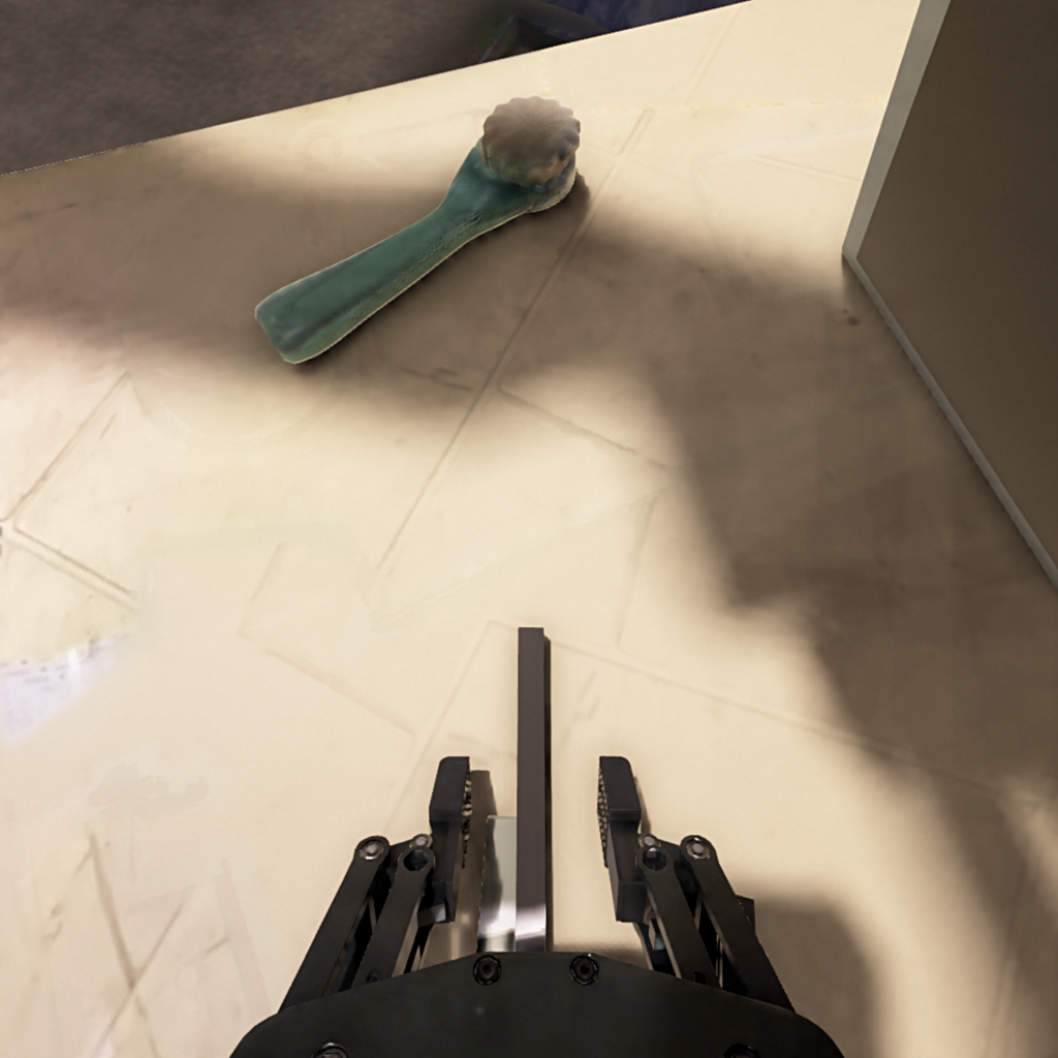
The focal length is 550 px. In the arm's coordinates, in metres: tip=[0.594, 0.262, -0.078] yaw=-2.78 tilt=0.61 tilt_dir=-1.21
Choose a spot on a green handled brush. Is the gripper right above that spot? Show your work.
Green handled brush: at (324, 307)
Spot straight below the gripper: (534, 790)
Gap right in the picture ≈ -0.071 m
Gap up in the picture ≈ 0.153 m
Picture right, in the arm's axes = (cos(yaw), sin(yaw)) = (cos(-2.78), sin(-2.78)) = (-0.935, -0.354)
Picture up, in the arm's axes = (-sin(yaw), cos(yaw)) = (0.354, -0.935)
Move = gap right * picture right + gap up * picture up = -0.071 * (-0.935, -0.354) + 0.153 * (0.354, -0.935) = (0.121, -0.118) m
Target = tip + move = (0.594, 0.262) + (0.121, -0.118) = (0.715, 0.144) m
Length of the move = sqrt(0.121^2 + (-0.118)^2) = 0.169 m
Lined up (within 0.02 m)? 0.169 >= 0.02, so no
